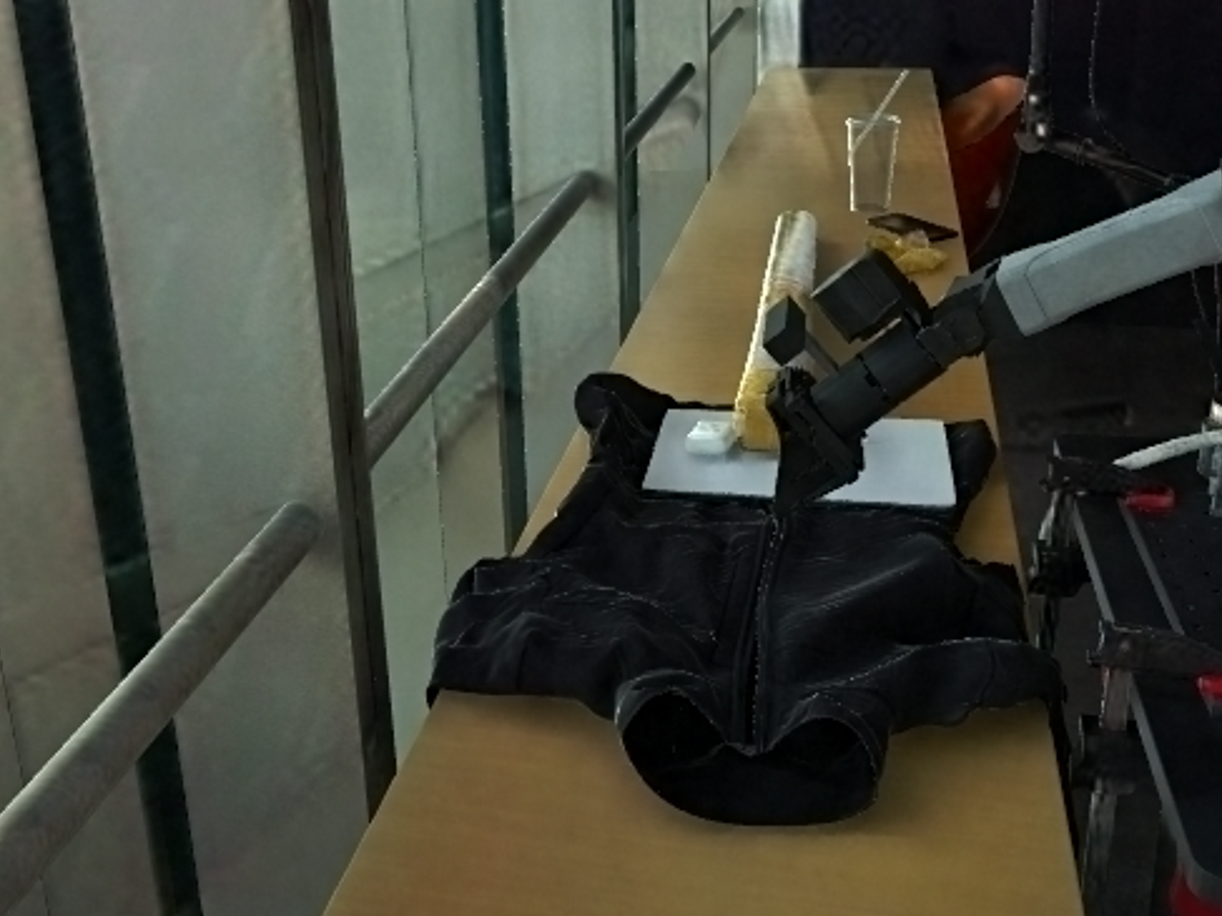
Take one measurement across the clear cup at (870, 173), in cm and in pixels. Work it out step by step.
Physical size ≈ 14.5 cm
Edge pixels: (868, 213), (873, 131)
Size in pixels = √((873 - 868)² + (213 - 131)²) = 82 px
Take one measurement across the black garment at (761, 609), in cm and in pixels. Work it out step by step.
Physical size ≈ 46.8 cm
Edge pixels: (467, 572), (1030, 644)
Size in pixels = √((1030 - 467)² + (644 - 572)²) = 568 px
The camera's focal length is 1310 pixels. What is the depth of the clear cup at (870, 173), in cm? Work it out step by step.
Distance from the camera = focal length · physical size / size in pixels = 1310 · 14.5 / 82 = 231.6 cm
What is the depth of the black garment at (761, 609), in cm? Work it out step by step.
Distance from the camera = focal length · physical size / size in pixels = 1310 · 46.8 / 568 = 107.9 cm
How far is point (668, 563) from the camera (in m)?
1.136
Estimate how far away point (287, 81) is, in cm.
84.2
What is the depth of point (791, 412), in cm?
111.4
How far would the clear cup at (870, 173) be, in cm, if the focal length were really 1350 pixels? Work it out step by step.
Distance from the camera = focal length · physical size / size in pixels = 1350 · 14.5 / 82 = 238.7 cm
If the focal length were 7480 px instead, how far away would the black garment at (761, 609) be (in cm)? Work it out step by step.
Distance from the camera = focal length · physical size / size in pixels = 7480 · 46.8 / 568 = 616.3 cm
